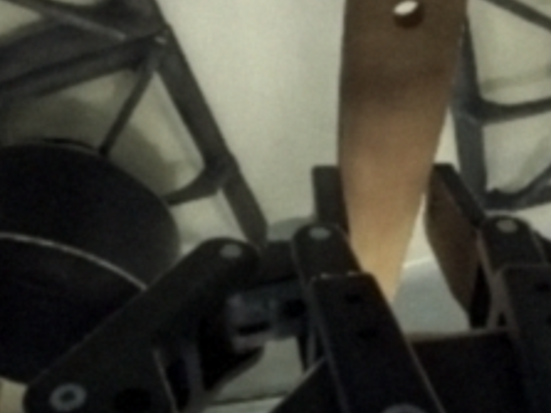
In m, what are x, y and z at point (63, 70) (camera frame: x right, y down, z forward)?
(-0.129, -0.081, 0.343)

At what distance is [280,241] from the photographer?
134 mm

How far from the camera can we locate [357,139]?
14.9 cm

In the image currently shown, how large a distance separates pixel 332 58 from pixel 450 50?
22.3 centimetres

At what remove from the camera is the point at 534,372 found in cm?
7.9

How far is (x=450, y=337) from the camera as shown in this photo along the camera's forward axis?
98mm

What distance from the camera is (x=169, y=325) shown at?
9.9 cm

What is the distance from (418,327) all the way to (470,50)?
0.730 feet

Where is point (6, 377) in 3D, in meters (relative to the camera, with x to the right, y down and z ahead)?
(-0.199, 0.130, 0.410)

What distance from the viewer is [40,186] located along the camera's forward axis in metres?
0.316

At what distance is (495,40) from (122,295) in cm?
33.1

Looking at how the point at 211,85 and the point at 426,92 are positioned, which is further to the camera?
the point at 211,85

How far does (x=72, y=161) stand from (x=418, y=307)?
288 millimetres

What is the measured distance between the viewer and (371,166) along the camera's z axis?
0.156 m

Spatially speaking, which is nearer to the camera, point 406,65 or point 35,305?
point 406,65

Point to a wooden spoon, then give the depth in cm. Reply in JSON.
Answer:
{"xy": [389, 154], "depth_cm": 15.3}

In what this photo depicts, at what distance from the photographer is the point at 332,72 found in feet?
1.164
